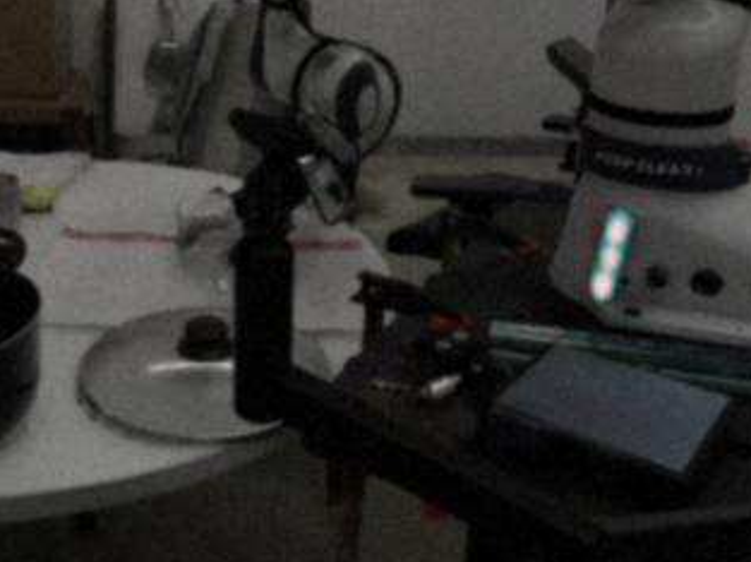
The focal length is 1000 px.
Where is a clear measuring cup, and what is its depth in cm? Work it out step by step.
Position in the image: (217, 231)
Edges: (208, 192), (208, 287)
Size in the image = 287 - 192 = 95 px
True size ≈ 11.4 cm
Depth = focal length * true size / size in the image = 1000 * 11.4 / 95 = 120.0 cm
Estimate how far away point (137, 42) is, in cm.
213.5
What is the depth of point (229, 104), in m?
1.967
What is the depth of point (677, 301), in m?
0.784
